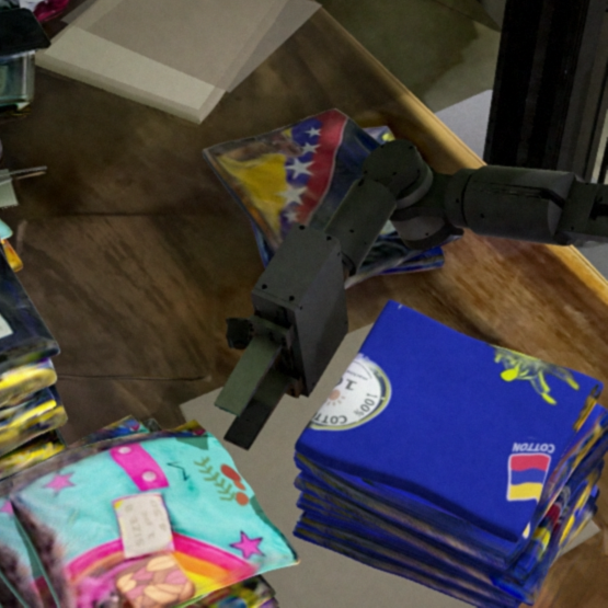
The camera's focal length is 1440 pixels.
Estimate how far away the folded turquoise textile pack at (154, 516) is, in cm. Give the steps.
Actual size ≈ 18.6 cm
Edge pixels: (35, 557), (248, 484)
Size in the image = √((248 - 35)² + (557 - 484)²) = 225 px
Distance = focal length × actual size / size in the image = 1440 × 18.6 / 225 = 119.0 cm
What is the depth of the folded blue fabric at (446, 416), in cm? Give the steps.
Actual size ≈ 19.0 cm
Edge pixels: (343, 374), (558, 462)
Size in the image = √((558 - 343)² + (462 - 374)²) = 232 px
Distance = focal length × actual size / size in the image = 1440 × 19.0 / 232 = 117.9 cm
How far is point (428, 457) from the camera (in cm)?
113.5
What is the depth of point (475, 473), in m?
1.12
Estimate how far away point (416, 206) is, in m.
1.38
